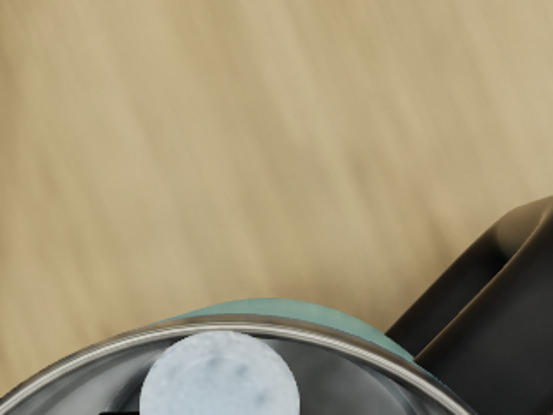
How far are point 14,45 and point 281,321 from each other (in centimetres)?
14.1

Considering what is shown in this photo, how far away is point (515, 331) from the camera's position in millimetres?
148

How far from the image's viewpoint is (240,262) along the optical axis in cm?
25.0

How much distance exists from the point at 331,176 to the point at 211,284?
36 mm

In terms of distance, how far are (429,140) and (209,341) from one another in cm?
13.0

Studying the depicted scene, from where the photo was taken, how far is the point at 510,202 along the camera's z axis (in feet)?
0.815

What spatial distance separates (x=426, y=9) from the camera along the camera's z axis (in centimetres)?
25.2

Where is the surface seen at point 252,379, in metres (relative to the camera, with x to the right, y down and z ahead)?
(-0.003, 0.020, 0.130)

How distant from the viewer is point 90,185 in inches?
9.93

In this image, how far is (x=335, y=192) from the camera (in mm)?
250

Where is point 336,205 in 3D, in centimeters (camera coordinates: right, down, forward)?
(1.3, 0.0, 25.0)

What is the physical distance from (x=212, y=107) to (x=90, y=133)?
2.8 cm

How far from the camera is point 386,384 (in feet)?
0.777

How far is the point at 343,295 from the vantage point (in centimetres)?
24.9

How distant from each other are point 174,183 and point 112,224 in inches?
0.65

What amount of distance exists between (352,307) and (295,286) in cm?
1.3

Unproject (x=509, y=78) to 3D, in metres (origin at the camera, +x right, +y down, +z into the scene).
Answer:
(0.052, -0.029, 0.250)

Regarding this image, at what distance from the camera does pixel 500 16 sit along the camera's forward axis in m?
0.251
